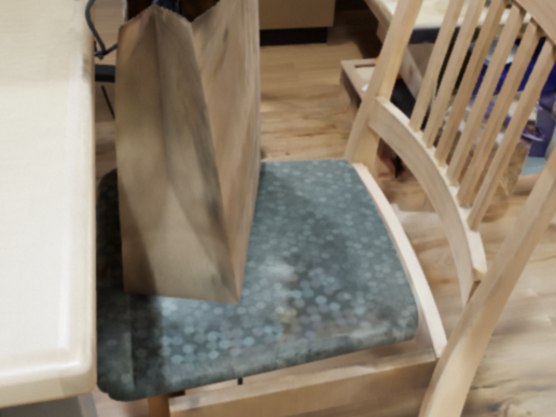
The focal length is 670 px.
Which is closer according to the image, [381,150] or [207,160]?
[207,160]

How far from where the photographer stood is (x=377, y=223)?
0.996 m

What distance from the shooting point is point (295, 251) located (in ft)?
3.099

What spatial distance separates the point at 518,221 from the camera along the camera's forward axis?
2.316ft

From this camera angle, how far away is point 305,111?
208.2 centimetres

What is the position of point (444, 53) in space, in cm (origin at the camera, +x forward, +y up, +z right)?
(92.6, 21.4, 23.0)

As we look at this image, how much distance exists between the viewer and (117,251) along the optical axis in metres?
0.932

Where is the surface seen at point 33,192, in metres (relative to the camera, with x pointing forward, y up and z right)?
(0.545, 0.013, -0.197)

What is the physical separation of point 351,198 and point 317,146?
0.919 metres

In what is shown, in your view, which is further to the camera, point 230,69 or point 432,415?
point 432,415

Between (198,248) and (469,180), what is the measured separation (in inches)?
13.83

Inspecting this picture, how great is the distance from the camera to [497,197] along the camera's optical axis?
1774mm

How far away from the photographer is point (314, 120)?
204.7cm

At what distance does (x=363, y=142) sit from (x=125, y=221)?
19.10 inches

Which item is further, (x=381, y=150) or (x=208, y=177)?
(x=381, y=150)

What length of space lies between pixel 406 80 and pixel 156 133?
4.161 feet

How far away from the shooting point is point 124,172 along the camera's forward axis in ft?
2.482
